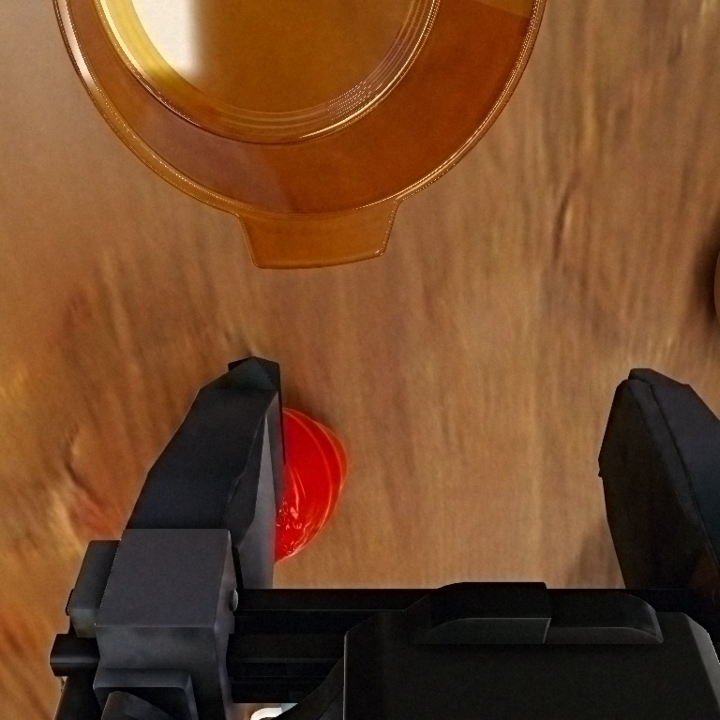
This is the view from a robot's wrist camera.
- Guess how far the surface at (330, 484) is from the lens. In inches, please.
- ~7.8 in.
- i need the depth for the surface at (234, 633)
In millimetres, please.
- ~98 mm.
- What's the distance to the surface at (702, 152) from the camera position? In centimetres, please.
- ~22.0 cm.
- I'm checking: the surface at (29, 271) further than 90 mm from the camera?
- Yes.
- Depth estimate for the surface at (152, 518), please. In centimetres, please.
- ~9.9 cm.
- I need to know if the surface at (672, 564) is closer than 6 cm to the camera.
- No.
